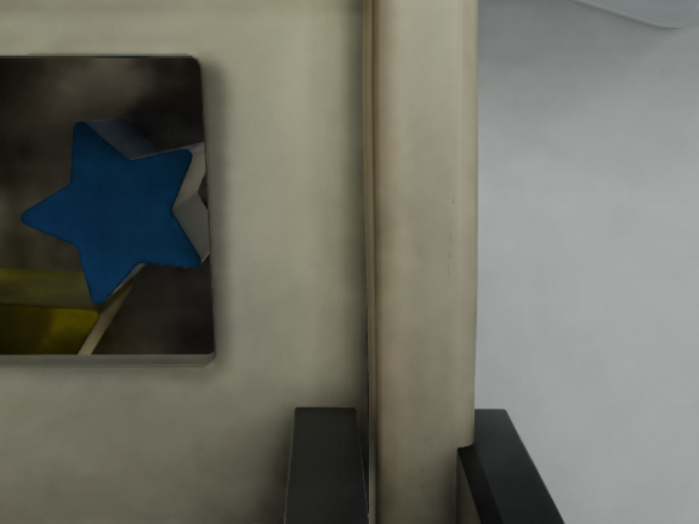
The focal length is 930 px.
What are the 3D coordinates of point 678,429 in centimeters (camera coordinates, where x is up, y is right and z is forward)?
(-4.4, 8.6, 24.7)

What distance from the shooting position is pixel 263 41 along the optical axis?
3.94 inches

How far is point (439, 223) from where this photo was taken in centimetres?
9.0

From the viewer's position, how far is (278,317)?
105 mm

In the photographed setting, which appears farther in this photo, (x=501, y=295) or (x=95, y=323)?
(x=501, y=295)

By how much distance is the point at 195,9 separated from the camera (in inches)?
3.92

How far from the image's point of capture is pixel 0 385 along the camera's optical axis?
106 mm

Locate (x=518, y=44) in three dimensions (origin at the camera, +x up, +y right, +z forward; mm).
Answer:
(53, 41, 229)

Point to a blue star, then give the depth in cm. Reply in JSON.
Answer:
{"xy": [102, 211], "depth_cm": 18.6}

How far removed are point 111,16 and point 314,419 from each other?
0.159ft

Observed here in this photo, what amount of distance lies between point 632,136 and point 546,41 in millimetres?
32

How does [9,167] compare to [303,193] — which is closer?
[303,193]

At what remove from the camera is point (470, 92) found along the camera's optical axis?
0.291 ft

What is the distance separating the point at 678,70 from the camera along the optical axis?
9.08 inches

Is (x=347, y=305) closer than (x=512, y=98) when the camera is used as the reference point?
Yes

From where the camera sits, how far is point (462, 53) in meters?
0.088

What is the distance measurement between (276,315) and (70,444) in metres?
0.028

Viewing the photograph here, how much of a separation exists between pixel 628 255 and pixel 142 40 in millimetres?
168
